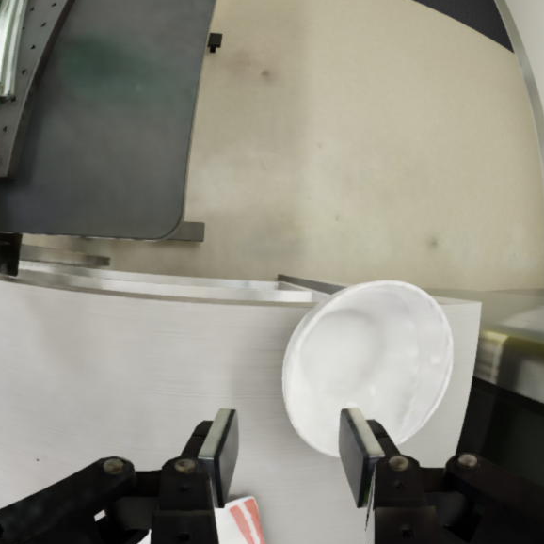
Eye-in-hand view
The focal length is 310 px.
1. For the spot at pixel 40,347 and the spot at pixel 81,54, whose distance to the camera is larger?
the spot at pixel 40,347
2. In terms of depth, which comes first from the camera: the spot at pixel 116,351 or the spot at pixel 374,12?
the spot at pixel 116,351
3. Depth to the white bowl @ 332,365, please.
26.1 cm
